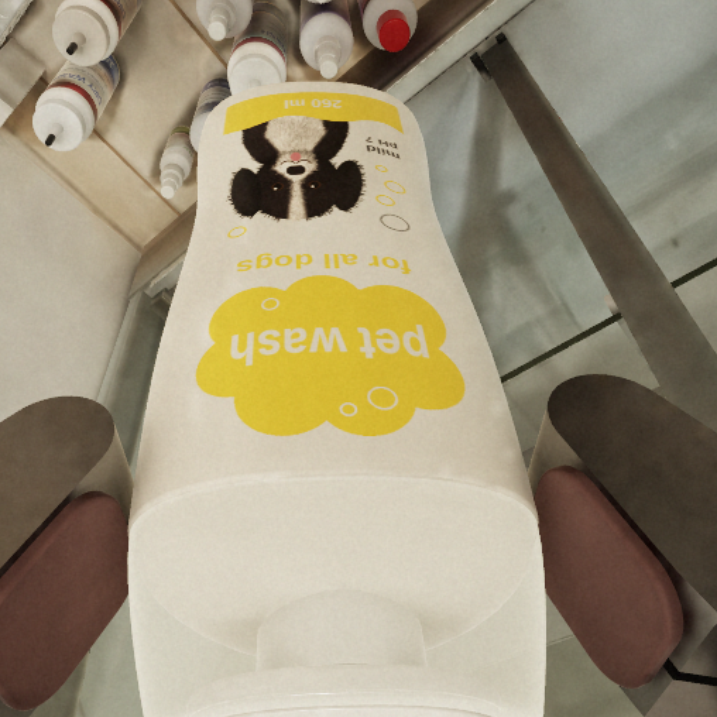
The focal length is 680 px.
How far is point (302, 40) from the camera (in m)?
0.587
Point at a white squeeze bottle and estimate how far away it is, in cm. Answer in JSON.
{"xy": [61, 110], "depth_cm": 59.6}
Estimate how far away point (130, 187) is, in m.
0.810
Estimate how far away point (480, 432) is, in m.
0.119
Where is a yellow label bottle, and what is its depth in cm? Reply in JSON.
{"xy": [323, 352], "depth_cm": 12.7}
